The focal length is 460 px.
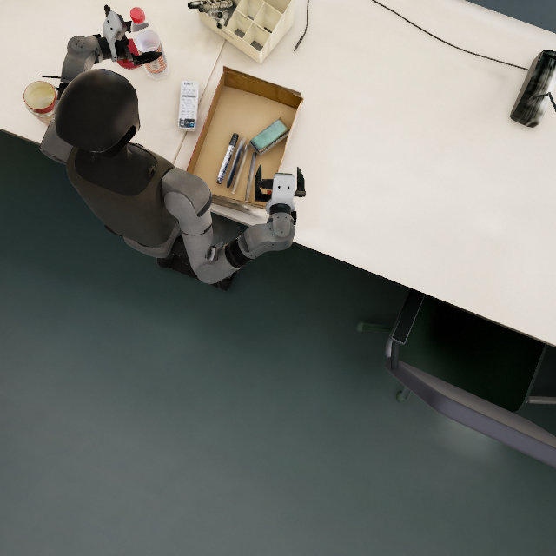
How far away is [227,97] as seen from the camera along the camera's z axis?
1.268m

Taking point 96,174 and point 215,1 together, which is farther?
point 215,1

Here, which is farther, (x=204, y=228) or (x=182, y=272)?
(x=182, y=272)

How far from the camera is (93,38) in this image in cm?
108.7

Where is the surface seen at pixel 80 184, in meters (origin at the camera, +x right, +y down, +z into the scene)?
(-0.391, -0.185, 0.913)

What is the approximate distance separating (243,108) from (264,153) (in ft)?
0.468

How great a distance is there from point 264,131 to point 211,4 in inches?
14.82

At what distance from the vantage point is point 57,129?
73.6cm

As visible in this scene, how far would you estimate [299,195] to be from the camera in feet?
3.441

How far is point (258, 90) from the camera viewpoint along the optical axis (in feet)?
4.105

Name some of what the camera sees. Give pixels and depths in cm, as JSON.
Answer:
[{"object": "white remote control", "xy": [188, 109], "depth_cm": 124.0}, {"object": "green whiteboard eraser", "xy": [279, 135], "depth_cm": 122.5}, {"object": "black elongated block", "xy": [532, 102], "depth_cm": 124.2}, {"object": "brown cardboard tray", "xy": [259, 103], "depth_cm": 126.9}, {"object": "clear water bottle", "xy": [144, 31], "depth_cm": 109.1}]

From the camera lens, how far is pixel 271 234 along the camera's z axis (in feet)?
3.241

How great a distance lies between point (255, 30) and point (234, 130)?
275 mm

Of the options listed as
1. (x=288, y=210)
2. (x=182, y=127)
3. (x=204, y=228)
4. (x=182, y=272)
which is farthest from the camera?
(x=182, y=272)

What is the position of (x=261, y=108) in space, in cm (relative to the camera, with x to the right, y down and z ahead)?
(-4.4, -46.6, 126.8)

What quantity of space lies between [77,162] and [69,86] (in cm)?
18.8

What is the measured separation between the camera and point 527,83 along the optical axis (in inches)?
49.89

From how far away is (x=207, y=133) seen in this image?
1254 mm
